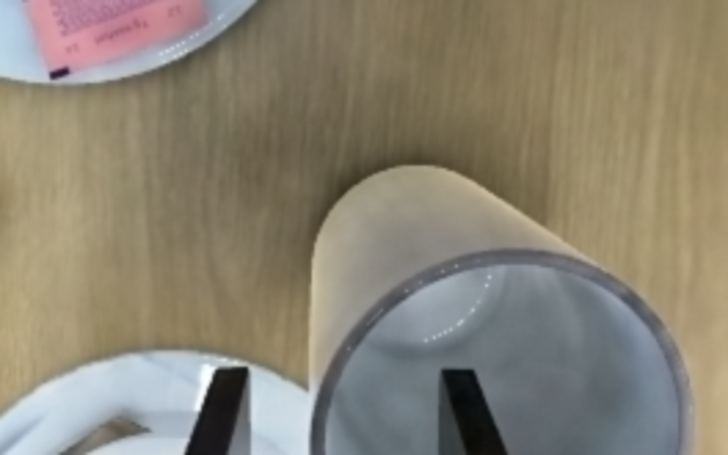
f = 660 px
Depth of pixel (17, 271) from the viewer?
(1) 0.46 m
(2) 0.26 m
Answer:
(2) 0.26 m
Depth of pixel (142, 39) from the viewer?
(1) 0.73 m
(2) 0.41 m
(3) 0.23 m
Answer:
(3) 0.23 m
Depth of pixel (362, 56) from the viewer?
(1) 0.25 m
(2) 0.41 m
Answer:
(1) 0.25 m
